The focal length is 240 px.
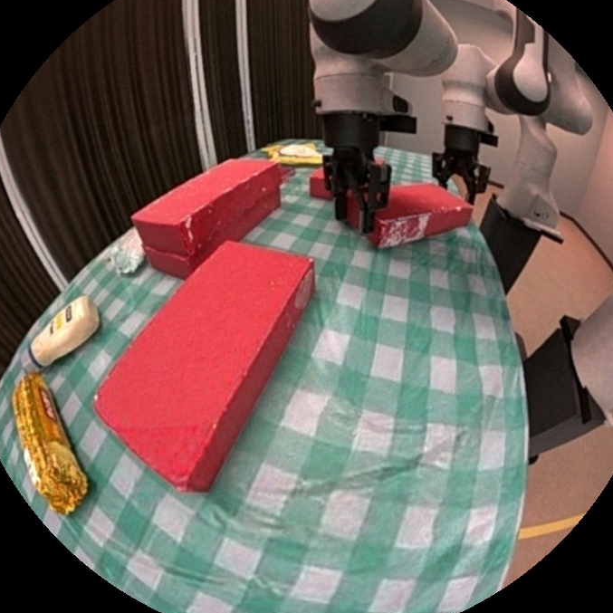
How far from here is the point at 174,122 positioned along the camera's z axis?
0.465 metres

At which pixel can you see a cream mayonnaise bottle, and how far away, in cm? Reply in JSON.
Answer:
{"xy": [53, 343], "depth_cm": 18.7}

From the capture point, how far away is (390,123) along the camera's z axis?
24.6 centimetres

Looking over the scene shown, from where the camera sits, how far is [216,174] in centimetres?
33.3

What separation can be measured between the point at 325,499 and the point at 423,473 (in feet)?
0.259

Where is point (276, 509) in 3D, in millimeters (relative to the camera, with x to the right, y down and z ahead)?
(-23, 152, 137)

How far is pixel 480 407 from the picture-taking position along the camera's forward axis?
175 mm

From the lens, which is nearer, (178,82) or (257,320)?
(257,320)

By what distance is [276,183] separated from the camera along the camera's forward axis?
0.379 meters

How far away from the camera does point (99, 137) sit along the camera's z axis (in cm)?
35.4

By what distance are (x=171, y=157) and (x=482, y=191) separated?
30.63 inches

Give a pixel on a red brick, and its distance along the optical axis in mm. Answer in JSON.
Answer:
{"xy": [163, 384], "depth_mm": 157}

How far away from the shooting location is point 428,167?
0.657 meters

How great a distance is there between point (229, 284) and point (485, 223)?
73.2 cm

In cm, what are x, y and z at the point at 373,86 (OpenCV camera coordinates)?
(7.5, -24.7, 18.6)

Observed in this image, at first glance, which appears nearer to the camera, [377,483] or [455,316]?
[377,483]

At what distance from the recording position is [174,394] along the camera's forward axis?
0.152 m

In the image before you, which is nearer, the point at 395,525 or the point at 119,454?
the point at 395,525

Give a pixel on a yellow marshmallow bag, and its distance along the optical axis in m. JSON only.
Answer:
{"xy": [311, 157], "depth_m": 0.598}

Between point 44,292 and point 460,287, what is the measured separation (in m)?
0.993
